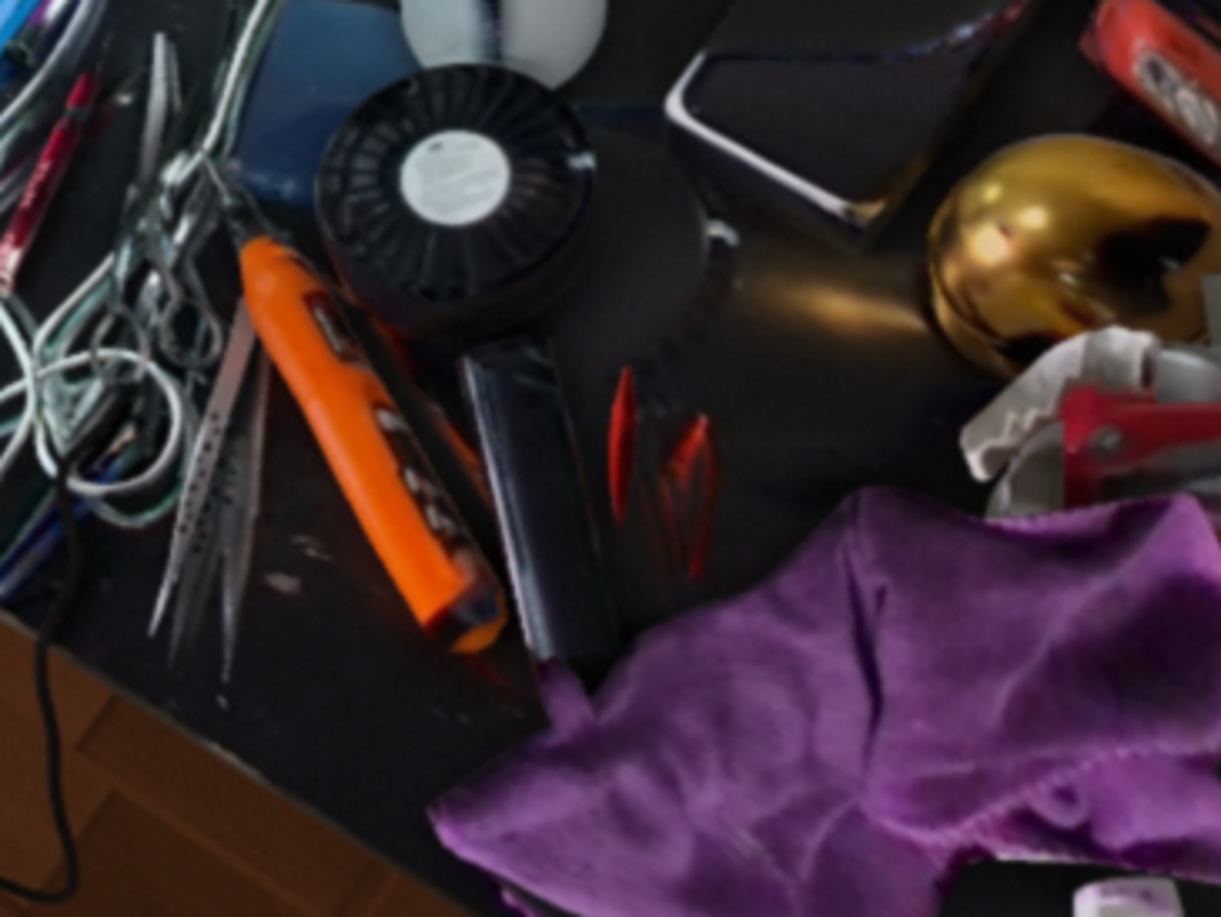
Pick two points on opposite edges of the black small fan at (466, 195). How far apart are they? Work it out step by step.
True span: about 9.5 cm
Edges: (334, 262), (585, 137)
Apparent span = sqrt((585 - 334)^2 + (262 - 137)^2) = 280 px
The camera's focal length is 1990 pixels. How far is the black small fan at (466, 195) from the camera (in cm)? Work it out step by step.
Depth = focal length * true span / apparent span = 1990 * 9.5 / 280 = 67.5 cm
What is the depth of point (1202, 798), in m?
0.556
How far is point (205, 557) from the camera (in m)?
0.670
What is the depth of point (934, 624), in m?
0.594
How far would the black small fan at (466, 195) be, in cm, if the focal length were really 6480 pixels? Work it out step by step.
Depth = focal length * true span / apparent span = 6480 * 9.5 / 280 = 219.9 cm
